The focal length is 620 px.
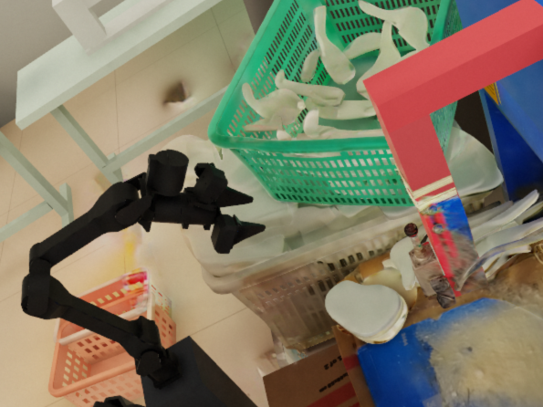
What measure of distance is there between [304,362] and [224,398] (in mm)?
213

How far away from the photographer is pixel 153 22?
8.973 feet

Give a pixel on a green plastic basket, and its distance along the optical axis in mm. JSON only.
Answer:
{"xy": [340, 137], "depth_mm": 1140}

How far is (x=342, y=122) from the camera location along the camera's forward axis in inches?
57.53

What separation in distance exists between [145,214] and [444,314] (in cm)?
58.1

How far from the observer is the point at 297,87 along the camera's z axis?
4.526ft

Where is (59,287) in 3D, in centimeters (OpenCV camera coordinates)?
(-40.5, 16.1, 116.3)

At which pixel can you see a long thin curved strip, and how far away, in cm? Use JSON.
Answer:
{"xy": [494, 250], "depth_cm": 85.5}

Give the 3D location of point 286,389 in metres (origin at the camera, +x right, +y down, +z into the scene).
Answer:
(0.030, 0.396, 1.314)

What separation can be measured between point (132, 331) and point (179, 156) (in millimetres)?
405

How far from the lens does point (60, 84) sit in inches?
108.00

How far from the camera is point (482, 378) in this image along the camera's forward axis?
3.469 ft

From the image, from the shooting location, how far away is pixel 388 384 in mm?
1121

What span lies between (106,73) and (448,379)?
2082mm

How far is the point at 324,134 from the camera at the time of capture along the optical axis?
1.148 meters

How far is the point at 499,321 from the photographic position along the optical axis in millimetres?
1115

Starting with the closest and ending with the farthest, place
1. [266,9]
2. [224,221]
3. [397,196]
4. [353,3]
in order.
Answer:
1. [224,221]
2. [397,196]
3. [353,3]
4. [266,9]

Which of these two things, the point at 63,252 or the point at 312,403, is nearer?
the point at 63,252

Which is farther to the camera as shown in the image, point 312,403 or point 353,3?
point 353,3
